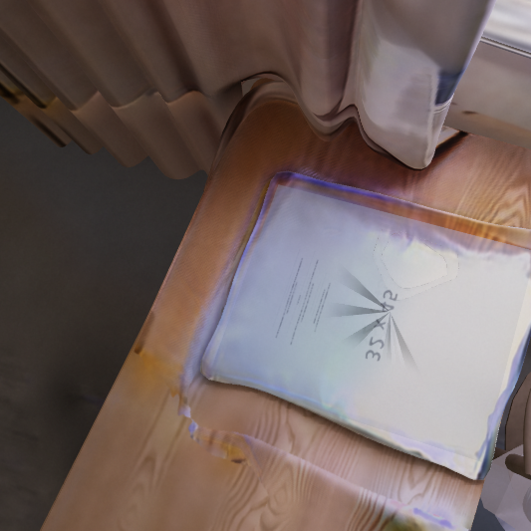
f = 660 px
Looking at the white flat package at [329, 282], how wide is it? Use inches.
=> 17.0 inches
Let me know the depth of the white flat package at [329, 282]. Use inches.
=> 41.5 inches
